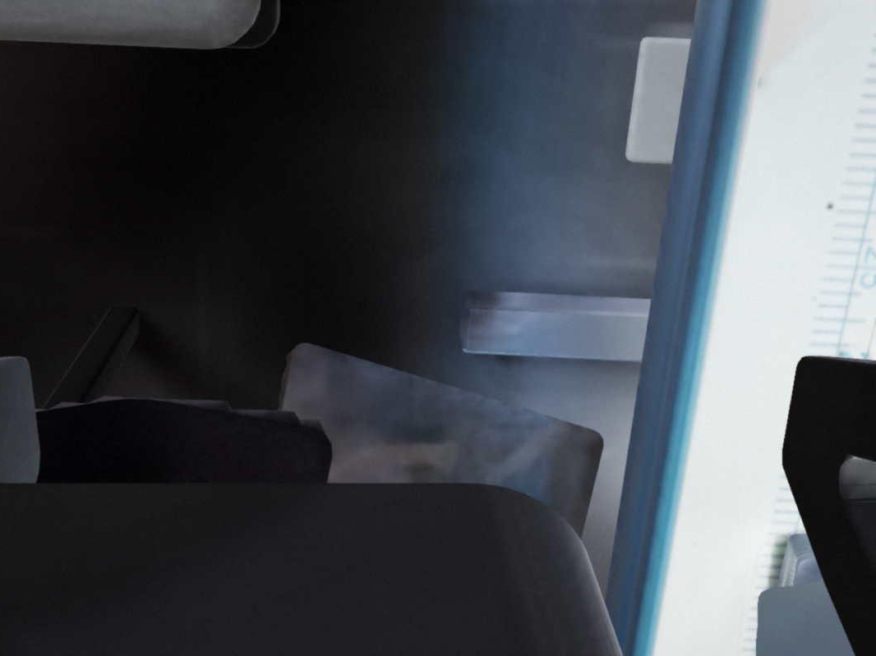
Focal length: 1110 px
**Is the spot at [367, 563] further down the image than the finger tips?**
yes

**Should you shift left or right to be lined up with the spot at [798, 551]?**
right

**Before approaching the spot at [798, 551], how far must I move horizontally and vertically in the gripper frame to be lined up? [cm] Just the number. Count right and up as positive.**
+10.0, -9.3

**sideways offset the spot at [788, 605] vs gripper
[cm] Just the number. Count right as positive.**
+9.5

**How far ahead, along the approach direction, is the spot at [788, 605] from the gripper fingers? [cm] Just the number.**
9.6

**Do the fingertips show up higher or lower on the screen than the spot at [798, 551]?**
higher

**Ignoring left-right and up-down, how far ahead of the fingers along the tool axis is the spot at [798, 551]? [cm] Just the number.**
10.8

